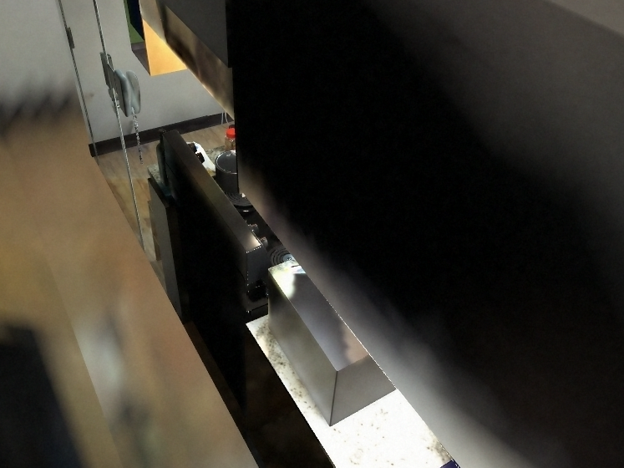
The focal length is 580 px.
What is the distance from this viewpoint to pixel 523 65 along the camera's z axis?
0.65 metres

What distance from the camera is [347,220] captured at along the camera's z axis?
111.6cm

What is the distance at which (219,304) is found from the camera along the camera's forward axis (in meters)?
2.41

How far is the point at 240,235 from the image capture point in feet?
6.10

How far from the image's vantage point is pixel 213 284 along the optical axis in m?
2.39

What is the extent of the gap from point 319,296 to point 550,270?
109.1 centimetres

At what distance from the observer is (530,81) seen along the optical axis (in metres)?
0.65

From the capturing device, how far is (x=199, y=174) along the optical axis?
82.02 inches

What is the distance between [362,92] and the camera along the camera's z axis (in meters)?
0.93

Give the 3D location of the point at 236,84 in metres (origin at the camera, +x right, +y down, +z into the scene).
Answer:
(-0.180, -0.357, 1.378)

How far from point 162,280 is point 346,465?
1.93 meters

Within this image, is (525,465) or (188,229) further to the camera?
(188,229)

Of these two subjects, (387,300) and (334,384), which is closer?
(387,300)

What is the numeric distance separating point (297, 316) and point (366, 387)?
0.974ft

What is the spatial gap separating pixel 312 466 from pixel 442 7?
211.4 cm

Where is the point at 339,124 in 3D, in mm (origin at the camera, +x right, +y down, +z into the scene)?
(49, -195, 1027)

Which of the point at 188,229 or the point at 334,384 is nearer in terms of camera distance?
the point at 334,384
